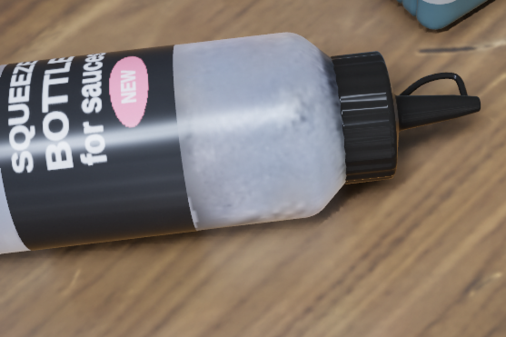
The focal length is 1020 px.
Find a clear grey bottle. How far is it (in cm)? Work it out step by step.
Pixel: (80, 123)
Edges: (155, 47), (176, 233)
Size in pixels = sqrt((176 - 155)**2 + (233 - 47)**2) = 187 px
Physical size ~ 6.0 cm
Distance from the camera = focal length * physical size / size in pixels = 1020 * 6.0 / 187 = 32.7 cm
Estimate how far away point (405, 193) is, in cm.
36.2
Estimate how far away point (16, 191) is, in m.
0.311
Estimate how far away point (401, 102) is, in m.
0.338
